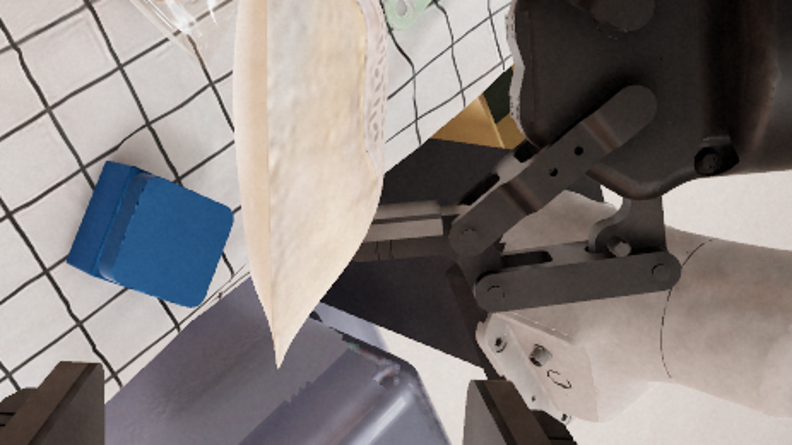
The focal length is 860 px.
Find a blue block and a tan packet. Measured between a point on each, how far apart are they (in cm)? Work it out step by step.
Blue block: at (130, 219), depth ≈ 44.8 cm
Tan packet: at (312, 233), depth ≈ 19.0 cm
Offset across the image ≈ 9.2 cm
Depth offset = 44.8 − 19.0 = 25.8 cm
Straight-line distance = √(offset across the image² + depth offset²) = √(9.2² + 25.8²) = 27.4 cm
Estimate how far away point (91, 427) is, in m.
0.142
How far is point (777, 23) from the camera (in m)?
0.209
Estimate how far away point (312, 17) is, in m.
0.172
